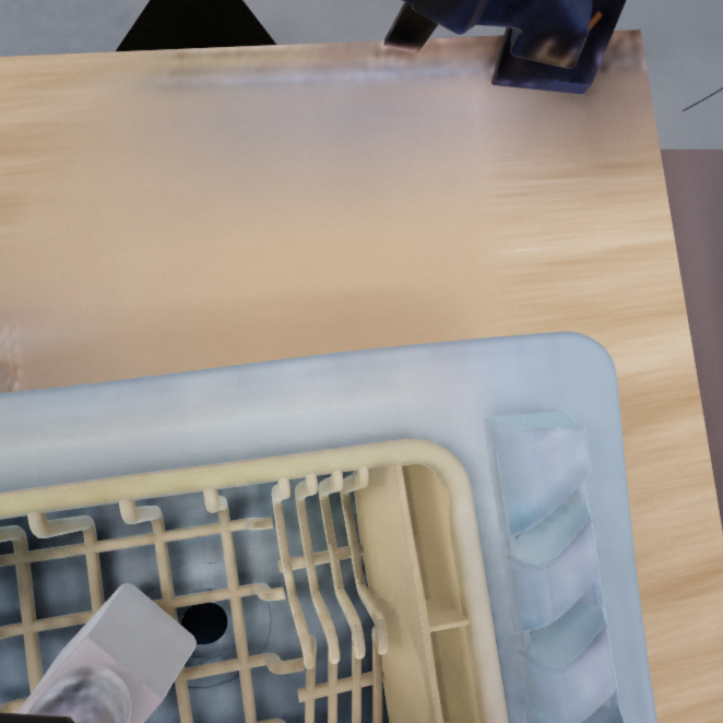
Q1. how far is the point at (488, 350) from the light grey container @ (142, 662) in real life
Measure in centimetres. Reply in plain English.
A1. The distance separating the light grey container @ (142, 662) and the point at (488, 350) is roughly 14.9 centimetres.

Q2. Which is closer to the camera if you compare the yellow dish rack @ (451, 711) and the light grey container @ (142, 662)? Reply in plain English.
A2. Of the light grey container @ (142, 662) and the yellow dish rack @ (451, 711), the one nearer the lens is the light grey container.

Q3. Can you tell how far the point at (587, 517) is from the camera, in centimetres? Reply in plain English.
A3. The distance from the camera to the point at (587, 517) is 18.6 centimetres.

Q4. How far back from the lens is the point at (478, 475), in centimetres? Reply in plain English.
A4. The camera sees the point at (478, 475) at a depth of 20.2 centimetres.

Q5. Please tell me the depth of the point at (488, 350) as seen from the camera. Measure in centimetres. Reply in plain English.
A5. The range from the camera to the point at (488, 350) is 21.0 centimetres.

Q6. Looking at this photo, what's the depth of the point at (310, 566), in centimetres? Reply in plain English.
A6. The camera's distance to the point at (310, 566) comes out to 21.7 centimetres.

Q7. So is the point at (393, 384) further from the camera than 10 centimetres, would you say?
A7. yes

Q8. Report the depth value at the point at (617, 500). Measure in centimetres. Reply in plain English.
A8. The depth at the point at (617, 500) is 20.9 centimetres.

